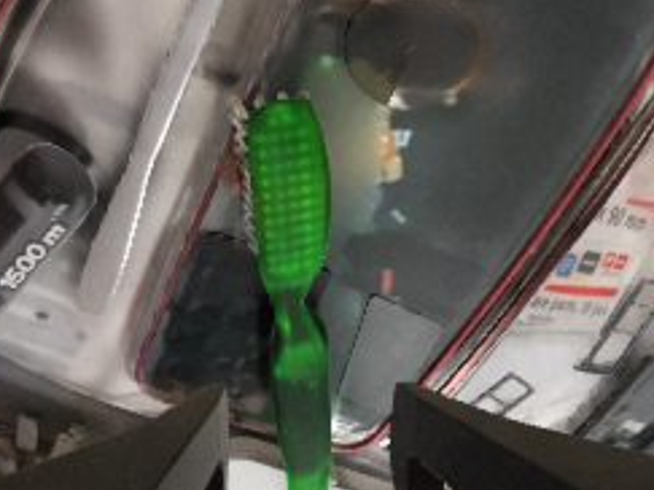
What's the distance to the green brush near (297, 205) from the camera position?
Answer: 11.6 cm.
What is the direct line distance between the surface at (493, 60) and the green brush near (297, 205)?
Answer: 5.0 cm.
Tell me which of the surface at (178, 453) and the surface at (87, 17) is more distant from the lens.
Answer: The surface at (87, 17).
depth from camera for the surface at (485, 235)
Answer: 14.0 cm.
